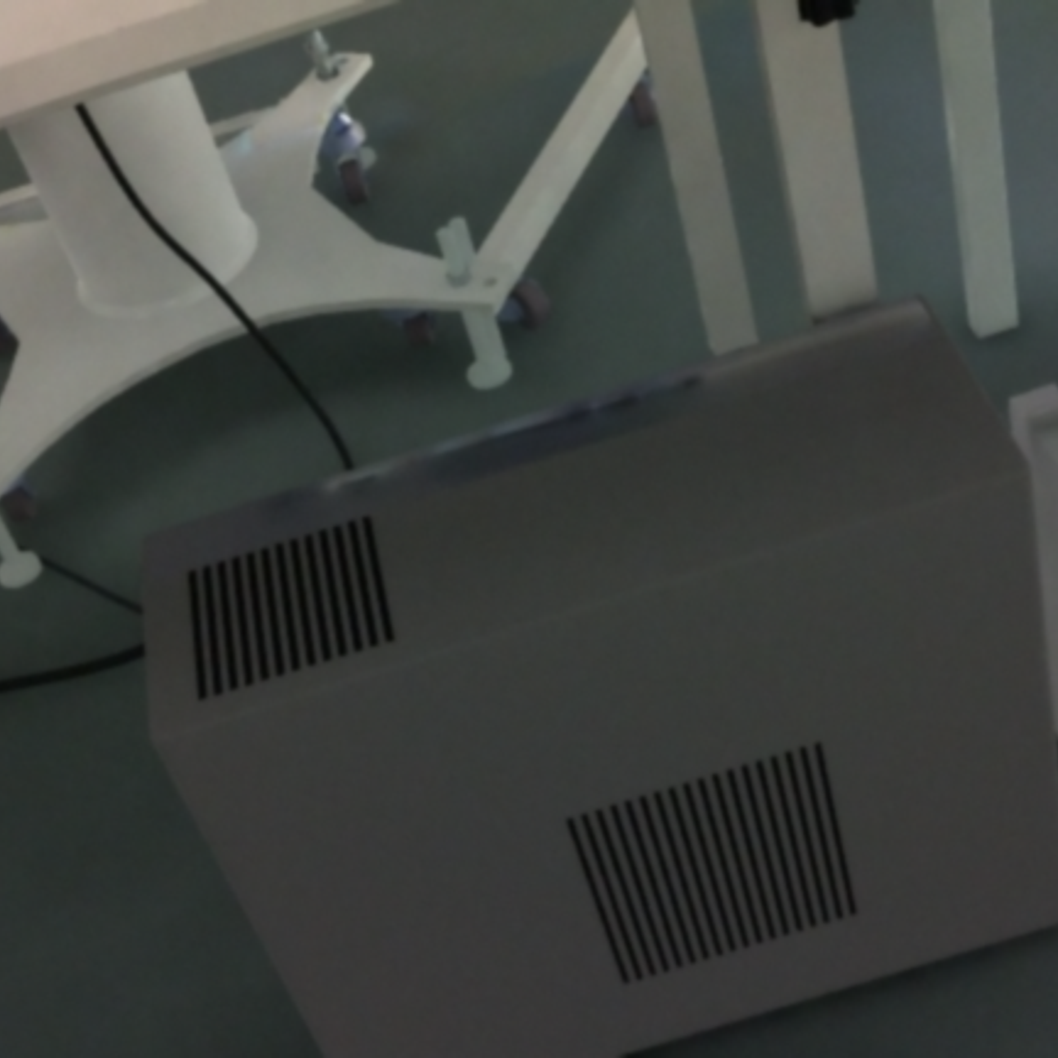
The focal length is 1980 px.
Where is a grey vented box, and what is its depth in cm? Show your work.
Pixel: (667, 728)
Edge pixels: (213, 850), (1043, 591)
Size in the image = sqrt((1043 - 213)^2 + (850 - 591)^2) = 869 px
Real size: about 49.5 cm
Depth = focal length * real size / size in the image = 1980 * 49.5 / 869 = 112.8 cm
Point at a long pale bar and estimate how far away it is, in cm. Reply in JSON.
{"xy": [973, 57], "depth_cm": 162.1}
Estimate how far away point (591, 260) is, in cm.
205.1
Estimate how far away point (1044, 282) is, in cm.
184.1
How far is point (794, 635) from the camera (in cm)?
110.7
